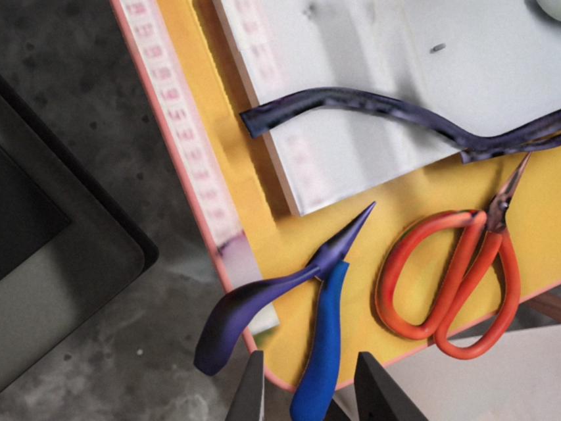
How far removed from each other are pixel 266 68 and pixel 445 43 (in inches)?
3.53

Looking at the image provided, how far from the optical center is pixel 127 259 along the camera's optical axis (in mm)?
581

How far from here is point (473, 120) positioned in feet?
0.573

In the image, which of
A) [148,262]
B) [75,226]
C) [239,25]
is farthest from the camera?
[148,262]

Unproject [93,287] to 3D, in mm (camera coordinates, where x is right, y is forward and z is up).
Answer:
(-315, 565, -129)

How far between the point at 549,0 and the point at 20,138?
662 millimetres

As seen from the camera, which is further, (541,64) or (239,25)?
(541,64)

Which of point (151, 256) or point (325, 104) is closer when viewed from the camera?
point (325, 104)

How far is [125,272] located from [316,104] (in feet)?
1.748

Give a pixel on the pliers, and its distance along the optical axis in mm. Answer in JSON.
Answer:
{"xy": [332, 275], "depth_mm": 173}

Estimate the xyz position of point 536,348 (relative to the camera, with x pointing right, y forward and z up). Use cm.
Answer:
(34.4, 47.5, -18.6)

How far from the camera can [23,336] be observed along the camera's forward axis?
0.546m

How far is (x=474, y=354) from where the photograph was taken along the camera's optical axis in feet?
0.640

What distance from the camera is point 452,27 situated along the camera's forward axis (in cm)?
16.9

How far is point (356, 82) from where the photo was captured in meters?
0.161

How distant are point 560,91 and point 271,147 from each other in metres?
0.155

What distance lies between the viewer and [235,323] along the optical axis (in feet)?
0.527

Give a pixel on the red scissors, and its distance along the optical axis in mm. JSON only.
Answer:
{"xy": [493, 243], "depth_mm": 190}

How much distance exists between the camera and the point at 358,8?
0.159m
